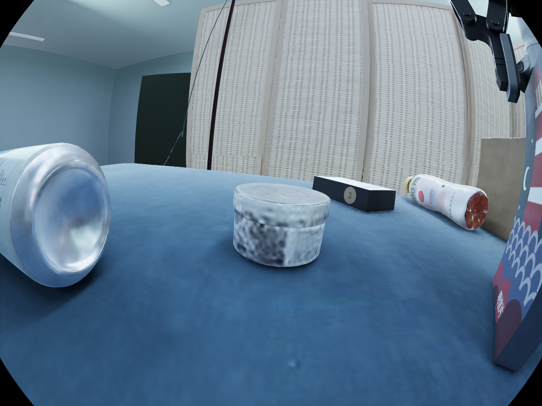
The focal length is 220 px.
<question>How far is the dark pole at (215, 105) from the white bottle at (474, 204) (centimeters)?</question>
<answer>89.9 cm</answer>
<question>Need depth of the surface at (259, 75) from the camera. (in centimeters)</question>
<answer>97.7 cm</answer>
<question>Pick the farther one: the drink can at (40, 235) or the dark pole at (215, 105).</question>
<answer>The dark pole</answer>
<question>How far away does the white bottle at (474, 204) sit from the point where this was shot (centimeters)?</question>
<answer>20.5 cm</answer>
<question>Let me know the depth of the surface at (257, 125). (in centimeters)</question>
<answer>104.4 cm</answer>
<question>What depth does the camera see the surface at (313, 10) at (centimeters)?</question>
<answer>78.8 cm</answer>
<question>Say the depth of the surface at (460, 144). (in centimeters)</question>
<answer>64.2 cm</answer>
<question>From this vantage point, how far off is the surface at (299, 179) (centimeters)?</question>
<answer>103.0 cm</answer>
